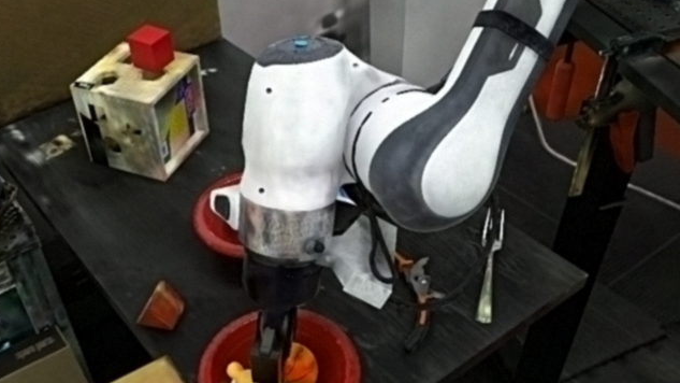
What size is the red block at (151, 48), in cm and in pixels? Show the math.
True size ≈ 7.7 cm
Opposite edges: (146, 24), (157, 73)
Size in the image = √((157 - 146)² + (73 - 24)²) = 50 px
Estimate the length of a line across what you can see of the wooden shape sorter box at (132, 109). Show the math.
True size ≈ 22.0 cm
Opposite edges: (73, 98), (208, 123)
Size in the image = √((208 - 73)² + (123 - 98)²) = 137 px
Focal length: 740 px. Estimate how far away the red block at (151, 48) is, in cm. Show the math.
Depth = focal length · true size / size in the image = 740 · 7.7 / 50 = 114.0 cm
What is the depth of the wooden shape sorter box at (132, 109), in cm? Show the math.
Depth = focal length · true size / size in the image = 740 · 22.0 / 137 = 118.8 cm
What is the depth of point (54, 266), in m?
2.075
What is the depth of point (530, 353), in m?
1.471
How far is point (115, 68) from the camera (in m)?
1.130
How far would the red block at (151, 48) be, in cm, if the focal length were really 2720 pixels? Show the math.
Depth = focal length · true size / size in the image = 2720 · 7.7 / 50 = 418.9 cm
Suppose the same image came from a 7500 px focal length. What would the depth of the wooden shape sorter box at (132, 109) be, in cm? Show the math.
Depth = focal length · true size / size in the image = 7500 · 22.0 / 137 = 1204.4 cm
